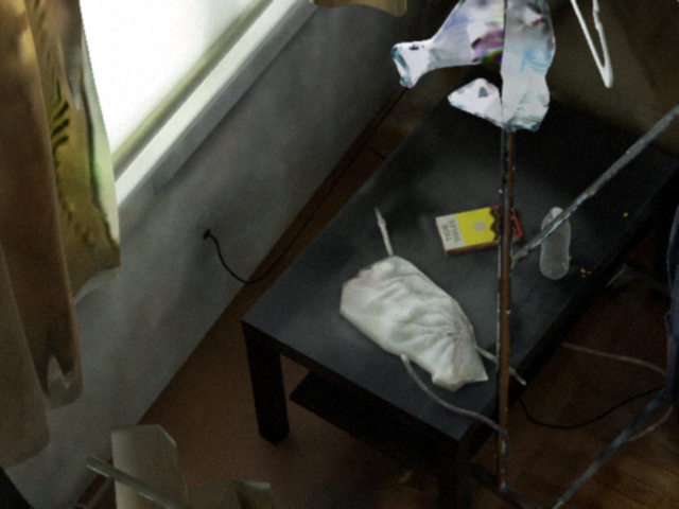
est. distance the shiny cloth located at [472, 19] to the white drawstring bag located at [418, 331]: 1.00 m
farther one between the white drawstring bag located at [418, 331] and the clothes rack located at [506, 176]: The white drawstring bag
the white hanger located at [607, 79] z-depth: 3.56 m
